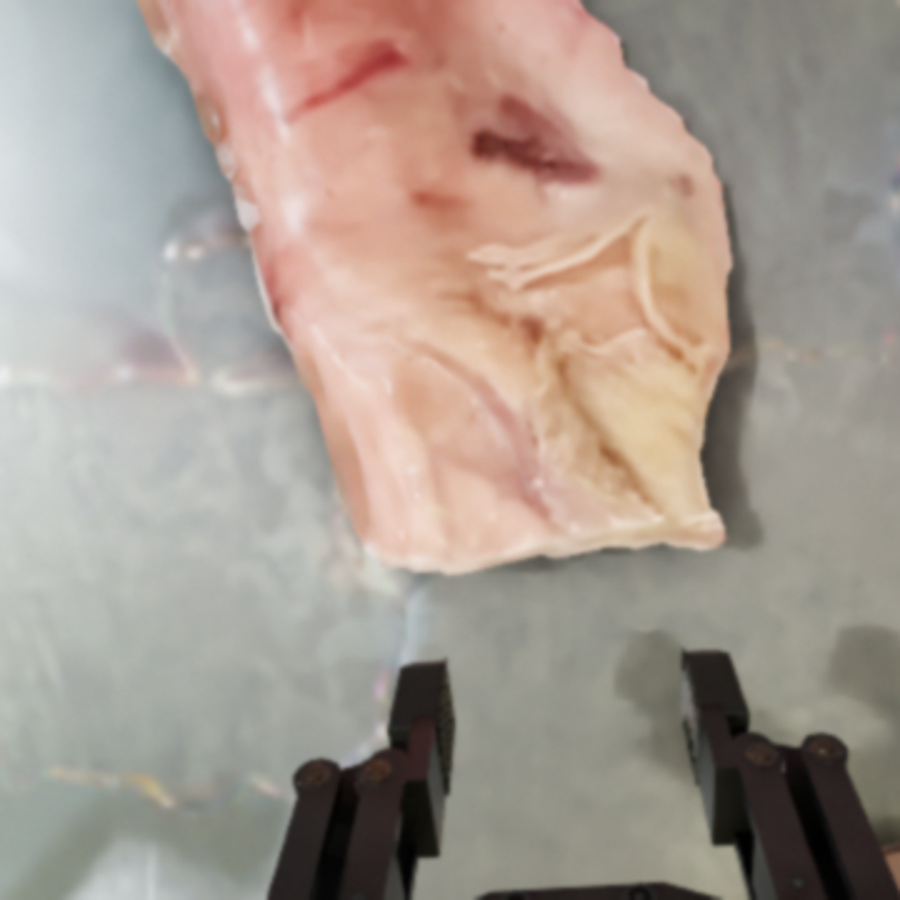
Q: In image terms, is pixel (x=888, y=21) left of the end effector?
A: no
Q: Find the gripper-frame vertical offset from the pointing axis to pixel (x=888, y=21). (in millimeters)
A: 111 up
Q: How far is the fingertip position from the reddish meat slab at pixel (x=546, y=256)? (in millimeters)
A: 90
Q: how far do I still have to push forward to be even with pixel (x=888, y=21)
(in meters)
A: 0.099
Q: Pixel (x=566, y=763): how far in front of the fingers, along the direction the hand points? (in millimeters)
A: 35
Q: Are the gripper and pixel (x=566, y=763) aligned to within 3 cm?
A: no
